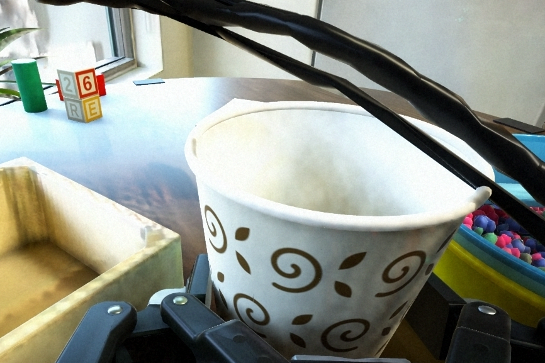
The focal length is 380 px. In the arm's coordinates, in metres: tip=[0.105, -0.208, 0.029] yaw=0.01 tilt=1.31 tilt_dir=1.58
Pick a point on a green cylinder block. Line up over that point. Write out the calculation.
Green cylinder block: at (36, 94)
Going straight down, the gripper lands at: (289, 328)
Gap right in the picture ≈ -0.281 m
Gap up in the picture ≈ 0.349 m
Picture right, in the arm's axes = (cos(yaw), sin(yaw)) = (cos(0.01), sin(0.01)) = (1.000, 0.010)
Picture up, in the arm's axes = (-sin(yaw), cos(yaw)) = (-0.010, 1.000)
Move = gap right × picture right + gap up × picture up = -0.281 × (1.000, 0.010) + 0.349 × (-0.010, 1.000) = (-0.284, 0.346) m
New position = tip + move = (0.105, -0.208) + (-0.284, 0.346) = (-0.179, 0.138) m
Distance to move = √((-0.284)² + 0.346²) = 0.448 m
Lined up before moving (within 0.02 m)? 0.448 ≥ 0.02, so no
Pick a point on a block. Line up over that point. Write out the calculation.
Block: at (85, 83)
Going straight down, the gripper lands at: (289, 328)
Gap right in the picture ≈ -0.205 m
Gap up in the picture ≈ 0.318 m
Picture right, in the arm's axes = (cos(yaw), sin(yaw)) = (cos(0.01), sin(0.01)) = (1.000, 0.010)
Picture up, in the arm's axes = (-sin(yaw), cos(yaw)) = (-0.010, 1.000)
Move = gap right × picture right + gap up × picture up = -0.205 × (1.000, 0.010) + 0.318 × (-0.010, 1.000) = (-0.208, 0.316) m
New position = tip + move = (0.105, -0.208) + (-0.208, 0.316) = (-0.103, 0.108) m
Distance to move = √((-0.208)² + 0.316²) = 0.378 m
Lined up before moving (within 0.02 m)? 0.378 ≥ 0.02, so no
